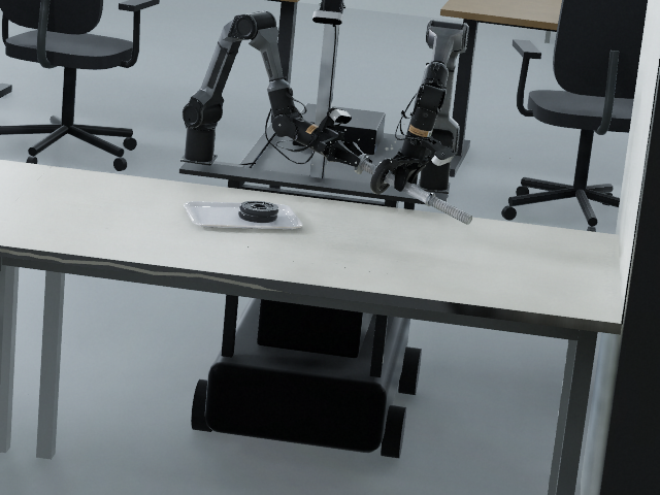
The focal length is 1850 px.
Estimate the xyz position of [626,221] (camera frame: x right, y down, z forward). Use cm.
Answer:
(68.8, -6.1, 429.7)

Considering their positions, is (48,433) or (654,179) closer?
(654,179)

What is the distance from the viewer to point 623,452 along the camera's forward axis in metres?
3.944

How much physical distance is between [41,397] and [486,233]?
1.226m

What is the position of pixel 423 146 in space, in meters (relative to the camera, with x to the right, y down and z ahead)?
(0.217, -0.234, 4.313)

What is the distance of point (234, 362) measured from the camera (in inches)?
192.97

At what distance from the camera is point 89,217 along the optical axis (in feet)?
14.121

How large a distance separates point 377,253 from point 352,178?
2.028ft

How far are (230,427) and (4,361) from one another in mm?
622

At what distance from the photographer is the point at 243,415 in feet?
16.052

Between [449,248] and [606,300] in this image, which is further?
[449,248]

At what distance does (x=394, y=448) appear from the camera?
496.2cm

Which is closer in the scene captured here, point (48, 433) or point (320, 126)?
point (320, 126)

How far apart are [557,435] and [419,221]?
63.8 cm

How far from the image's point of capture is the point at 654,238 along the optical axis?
3.808 meters

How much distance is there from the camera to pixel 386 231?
4422 millimetres

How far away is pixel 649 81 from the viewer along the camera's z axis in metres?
4.074
